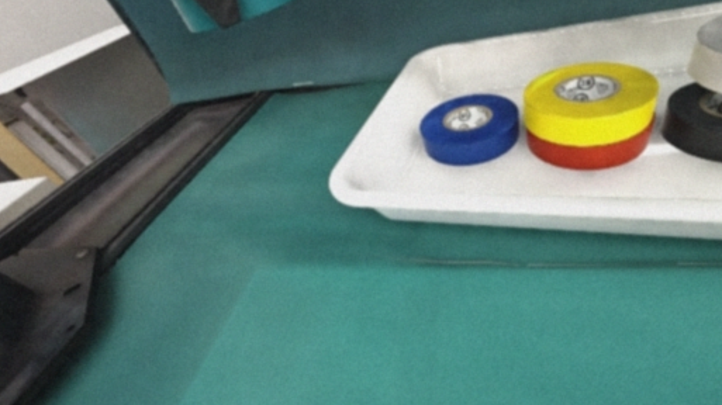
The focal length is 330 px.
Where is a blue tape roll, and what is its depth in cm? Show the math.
Pixel: (496, 134)
Opposite edges: (419, 130), (518, 130)
Span in pixels = 518 - 419 = 99 px
Real span ≈ 7.4 cm
Depth = focal length · real span / span in pixels = 330 · 7.4 / 99 = 24.7 cm
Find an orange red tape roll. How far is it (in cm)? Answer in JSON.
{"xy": [636, 142], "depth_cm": 19.8}
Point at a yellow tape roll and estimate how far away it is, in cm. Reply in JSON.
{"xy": [573, 107], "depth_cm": 19.9}
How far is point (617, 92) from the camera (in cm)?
20.0
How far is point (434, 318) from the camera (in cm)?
15.2
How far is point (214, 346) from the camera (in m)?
0.170
